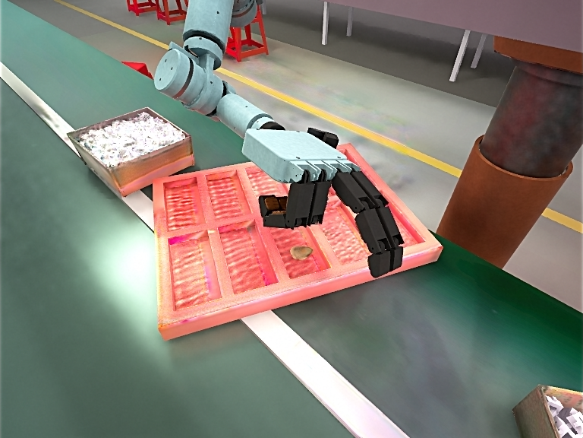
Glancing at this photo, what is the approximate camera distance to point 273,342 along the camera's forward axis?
0.453 metres

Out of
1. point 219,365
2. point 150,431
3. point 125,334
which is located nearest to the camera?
point 150,431

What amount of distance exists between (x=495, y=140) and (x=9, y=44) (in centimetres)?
186.0

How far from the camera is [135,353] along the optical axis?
1.485 ft

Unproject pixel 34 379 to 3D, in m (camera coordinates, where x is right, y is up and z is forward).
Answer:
(-0.334, -0.207, 0.429)

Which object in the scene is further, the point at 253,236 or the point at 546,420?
the point at 253,236

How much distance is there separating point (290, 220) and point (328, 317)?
0.193 meters

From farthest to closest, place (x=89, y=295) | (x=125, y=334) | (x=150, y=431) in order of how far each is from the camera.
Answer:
1. (x=89, y=295)
2. (x=125, y=334)
3. (x=150, y=431)

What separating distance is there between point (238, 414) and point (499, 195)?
0.538 m

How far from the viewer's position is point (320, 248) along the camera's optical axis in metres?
0.531

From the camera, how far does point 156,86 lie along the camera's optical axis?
470 mm

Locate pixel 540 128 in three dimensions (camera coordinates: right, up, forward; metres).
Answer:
(0.372, 0.134, 0.494)

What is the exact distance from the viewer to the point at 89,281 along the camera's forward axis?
538mm

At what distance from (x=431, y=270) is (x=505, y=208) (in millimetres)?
187

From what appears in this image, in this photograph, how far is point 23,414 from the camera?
15.74 inches

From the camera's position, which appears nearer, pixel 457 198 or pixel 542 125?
pixel 542 125

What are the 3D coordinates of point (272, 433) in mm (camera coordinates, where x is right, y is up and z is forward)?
(-22, -249, 383)

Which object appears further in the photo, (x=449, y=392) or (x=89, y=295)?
(x=89, y=295)

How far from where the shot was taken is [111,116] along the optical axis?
3.050 ft

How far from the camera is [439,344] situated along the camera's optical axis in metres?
0.450

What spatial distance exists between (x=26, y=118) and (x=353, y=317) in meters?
1.057

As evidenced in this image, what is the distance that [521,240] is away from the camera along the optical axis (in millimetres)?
650

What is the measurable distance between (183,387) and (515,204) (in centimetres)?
59.8
